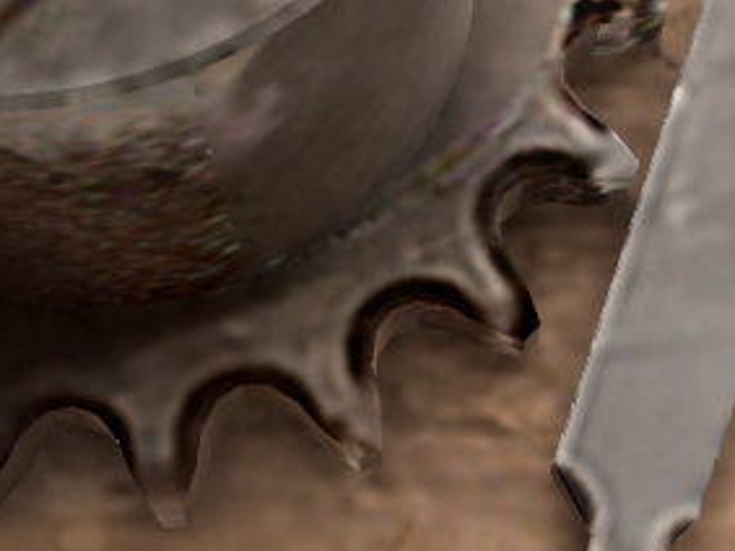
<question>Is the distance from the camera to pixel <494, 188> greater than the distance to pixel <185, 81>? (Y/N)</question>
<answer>Y</answer>
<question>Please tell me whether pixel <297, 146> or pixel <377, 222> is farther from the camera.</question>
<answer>pixel <377, 222></answer>
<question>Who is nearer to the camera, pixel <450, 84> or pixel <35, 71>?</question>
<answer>pixel <35, 71></answer>
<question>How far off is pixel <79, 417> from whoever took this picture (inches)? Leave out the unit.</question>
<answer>8.4</answer>
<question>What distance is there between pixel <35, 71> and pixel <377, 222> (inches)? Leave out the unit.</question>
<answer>2.7</answer>
